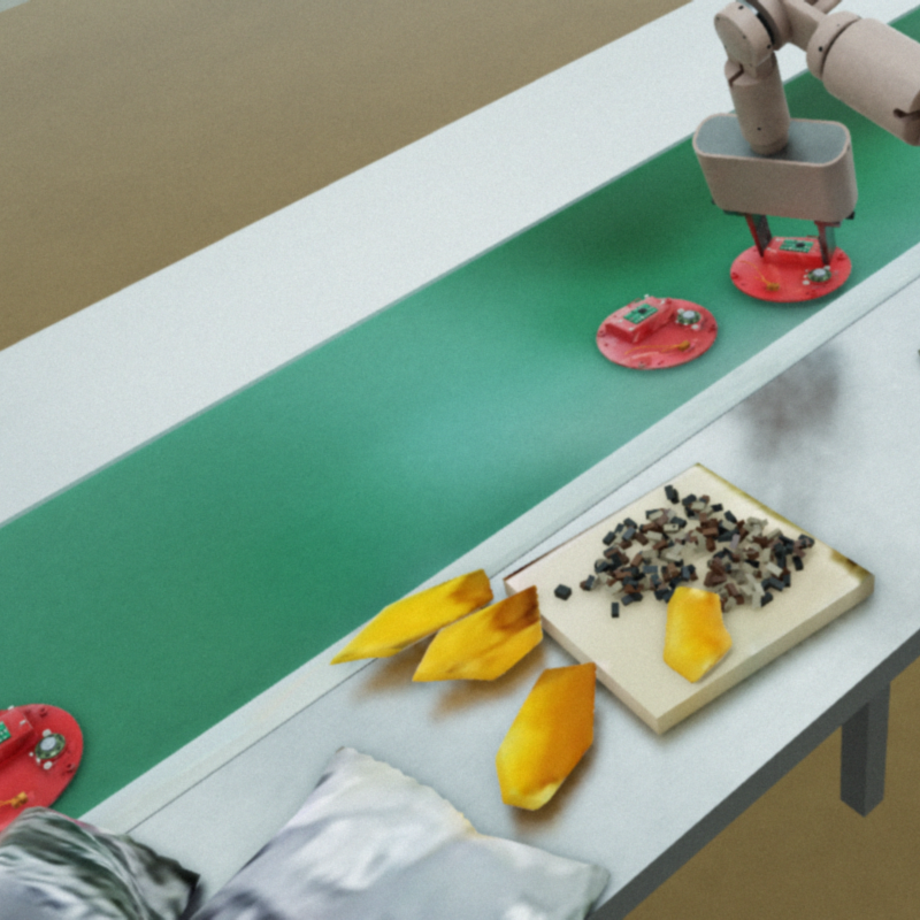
How long is the yellow-orange angular chunk seen at x=469, y=642, measured along its longest visible side?
1) 0.115 m 2) 0.071 m
1)
Let's figure out how wide the yellow-orange faceted chunk seen at x=534, y=748 is.
1) 0.110 m 2) 0.214 m 3) 0.057 m 4) 0.029 m
3)
depth from camera for the yellow-orange angular chunk seen at x=469, y=642
1) 0.971 m 2) 0.670 m
1)
